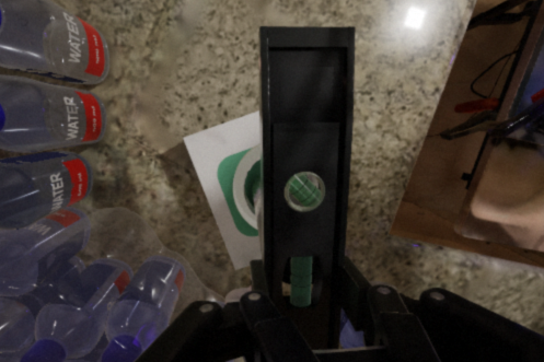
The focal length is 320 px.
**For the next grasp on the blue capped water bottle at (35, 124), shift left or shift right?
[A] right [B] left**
B

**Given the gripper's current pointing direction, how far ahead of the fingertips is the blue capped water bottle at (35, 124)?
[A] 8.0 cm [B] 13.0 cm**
B

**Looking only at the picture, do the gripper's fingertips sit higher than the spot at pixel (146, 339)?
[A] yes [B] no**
A

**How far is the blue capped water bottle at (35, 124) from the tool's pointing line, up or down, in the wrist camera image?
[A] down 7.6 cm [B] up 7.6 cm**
B

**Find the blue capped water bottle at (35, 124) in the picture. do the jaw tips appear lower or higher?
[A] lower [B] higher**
A

